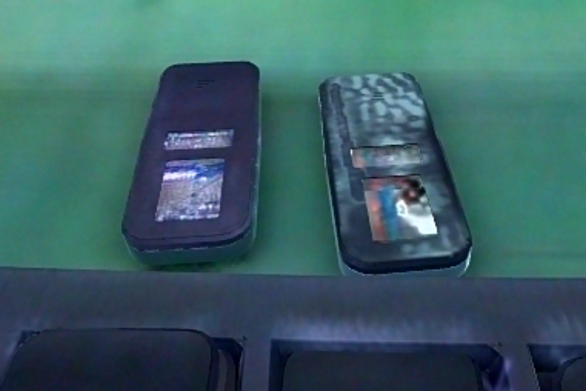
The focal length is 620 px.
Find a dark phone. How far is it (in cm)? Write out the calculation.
Location: (374, 228)
Edges: (327, 186), (450, 168)
Span in pixels = √((450 − 327)² + (186 − 168)²) = 124 px
Real span ≈ 4.8 cm
Distance = focal length × real span / span in pixels = 620 × 4.8 / 124 = 24.0 cm
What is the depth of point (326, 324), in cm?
14.7
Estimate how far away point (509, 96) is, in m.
0.306
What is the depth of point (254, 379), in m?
0.138
